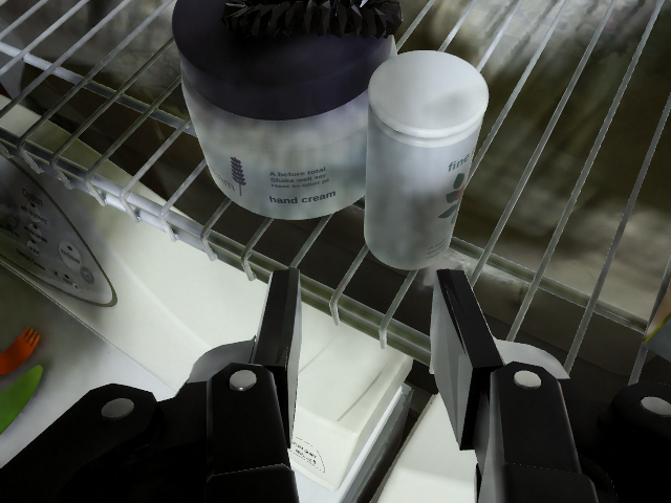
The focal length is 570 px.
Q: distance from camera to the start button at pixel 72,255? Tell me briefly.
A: Approximately 21.2 in.
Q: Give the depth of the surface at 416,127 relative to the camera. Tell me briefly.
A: 7.3 in or so.
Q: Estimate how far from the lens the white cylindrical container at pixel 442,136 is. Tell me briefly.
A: The camera is 7.4 in from the white cylindrical container at pixel 442,136.
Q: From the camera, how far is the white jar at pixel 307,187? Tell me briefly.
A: That's 10.0 in.
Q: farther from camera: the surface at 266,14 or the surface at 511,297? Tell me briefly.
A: My answer is the surface at 511,297.
